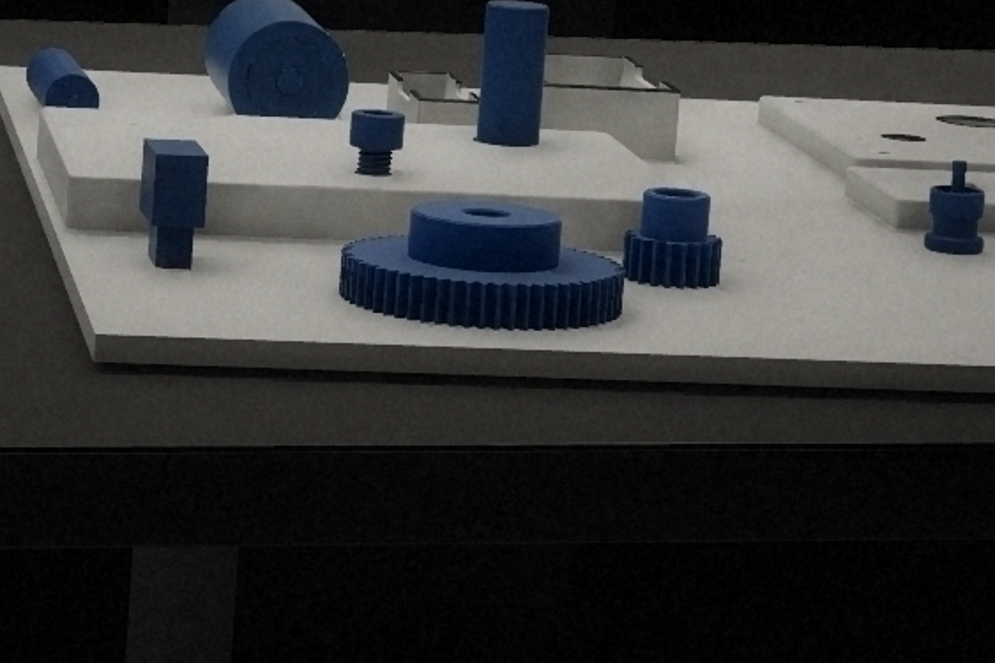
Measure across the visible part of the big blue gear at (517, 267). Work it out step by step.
Physical span ≈ 6.2 cm
Edges: (341, 256), (623, 274)
Span in pixels = √((623 − 341)² + (274 − 256)²) = 283 px
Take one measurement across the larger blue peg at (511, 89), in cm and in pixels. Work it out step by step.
Physical span ≈ 3.7 cm
Edges: (507, 146), (518, 1)
Span in pixels = √((518 − 507)² + (146 − 1)²) = 145 px
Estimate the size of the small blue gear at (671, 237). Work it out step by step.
Physical span ≈ 2.3 cm
Edges: (625, 234), (722, 242)
Span in pixels = √((722 − 625)² + (242 − 234)²) = 97 px
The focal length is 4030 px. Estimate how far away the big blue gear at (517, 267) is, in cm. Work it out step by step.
Depth = focal length × physical span ÷ span in pixels = 4030 × 6.2 ÷ 283 = 88.3 cm
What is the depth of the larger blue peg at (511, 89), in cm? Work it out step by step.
Depth = focal length × physical span ÷ span in pixels = 4030 × 3.7 ÷ 145 = 102.8 cm
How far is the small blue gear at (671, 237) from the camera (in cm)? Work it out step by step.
Depth = focal length × physical span ÷ span in pixels = 4030 × 2.3 ÷ 97 = 95.6 cm
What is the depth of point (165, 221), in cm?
90.3
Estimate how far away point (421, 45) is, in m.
1.379
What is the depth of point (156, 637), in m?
1.659
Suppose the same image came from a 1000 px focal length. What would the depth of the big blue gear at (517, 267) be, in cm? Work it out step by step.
Depth = focal length × physical span ÷ span in pixels = 1000 × 6.2 ÷ 283 = 21.9 cm
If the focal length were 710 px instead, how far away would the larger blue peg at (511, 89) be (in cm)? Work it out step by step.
Depth = focal length × physical span ÷ span in pixels = 710 × 3.7 ÷ 145 = 18.1 cm
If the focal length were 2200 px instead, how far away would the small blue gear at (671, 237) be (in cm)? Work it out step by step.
Depth = focal length × physical span ÷ span in pixels = 2200 × 2.3 ÷ 97 = 52.2 cm
